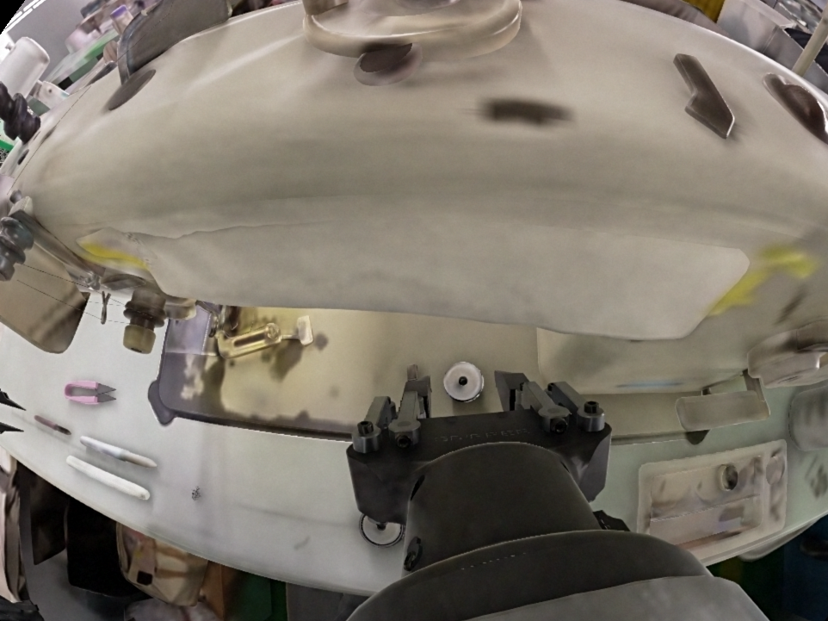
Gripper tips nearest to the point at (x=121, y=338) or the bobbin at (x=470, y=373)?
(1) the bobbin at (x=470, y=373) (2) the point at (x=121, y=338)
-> 1
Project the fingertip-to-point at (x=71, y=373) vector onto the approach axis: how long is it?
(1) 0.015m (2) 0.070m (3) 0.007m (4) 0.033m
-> 4
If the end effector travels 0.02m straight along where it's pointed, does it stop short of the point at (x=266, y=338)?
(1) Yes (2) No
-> 1
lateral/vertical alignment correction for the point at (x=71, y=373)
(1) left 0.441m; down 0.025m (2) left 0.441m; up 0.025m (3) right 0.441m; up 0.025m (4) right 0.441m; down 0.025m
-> 1
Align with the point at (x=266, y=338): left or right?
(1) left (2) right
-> 1
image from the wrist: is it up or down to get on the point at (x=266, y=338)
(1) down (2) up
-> 2
